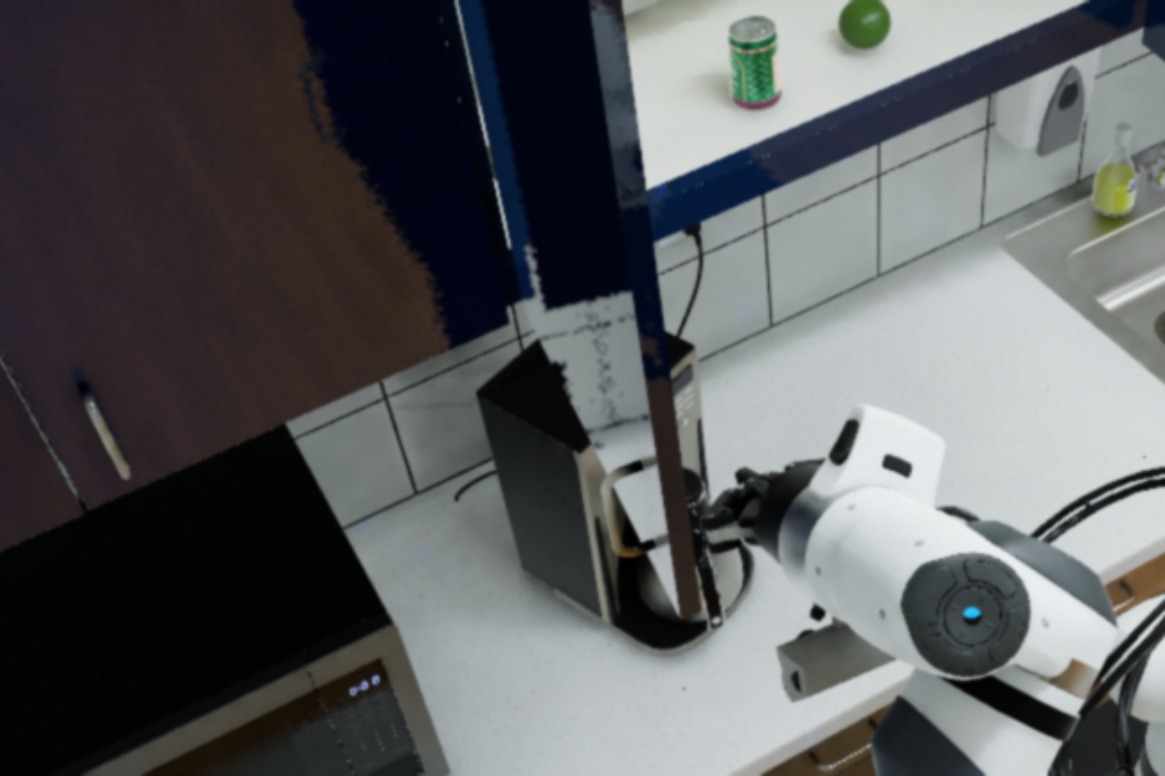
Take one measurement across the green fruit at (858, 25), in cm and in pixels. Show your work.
Actual size ~ 6.0 cm
Edge pixels: (837, 25), (891, 25)
Size in pixels = 891 - 837 = 54 px
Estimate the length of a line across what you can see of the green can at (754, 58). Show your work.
Actual size ~ 10.2 cm
Edge pixels: (752, 16), (757, 110)
Size in pixels = sqrt((757 - 752)**2 + (110 - 16)**2) = 94 px
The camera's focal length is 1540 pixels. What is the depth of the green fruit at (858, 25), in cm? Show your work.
Depth = focal length * actual size / size in pixels = 1540 * 6.0 / 54 = 171.1 cm
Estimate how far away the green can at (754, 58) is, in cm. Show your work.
Depth = focal length * actual size / size in pixels = 1540 * 10.2 / 94 = 167.1 cm
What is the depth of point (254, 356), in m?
1.482
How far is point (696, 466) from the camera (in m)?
2.006
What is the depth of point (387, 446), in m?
2.149
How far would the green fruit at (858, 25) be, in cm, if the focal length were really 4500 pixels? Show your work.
Depth = focal length * actual size / size in pixels = 4500 * 6.0 / 54 = 500.0 cm
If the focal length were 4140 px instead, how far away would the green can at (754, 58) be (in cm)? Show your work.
Depth = focal length * actual size / size in pixels = 4140 * 10.2 / 94 = 449.2 cm
